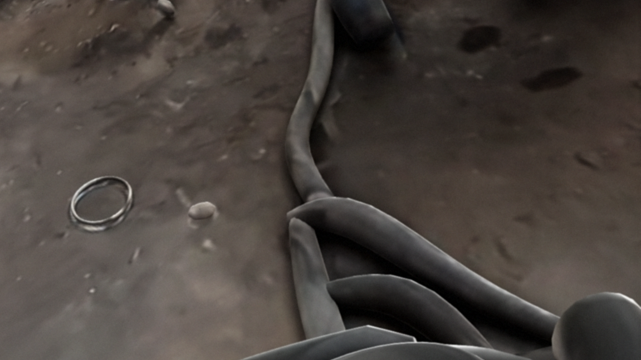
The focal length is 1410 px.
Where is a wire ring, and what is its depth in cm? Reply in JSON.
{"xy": [84, 187], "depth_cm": 88.8}
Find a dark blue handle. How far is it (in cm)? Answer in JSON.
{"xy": [372, 32], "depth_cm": 90.4}
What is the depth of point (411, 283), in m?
0.762
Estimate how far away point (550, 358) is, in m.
0.645
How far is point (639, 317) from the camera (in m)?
0.596
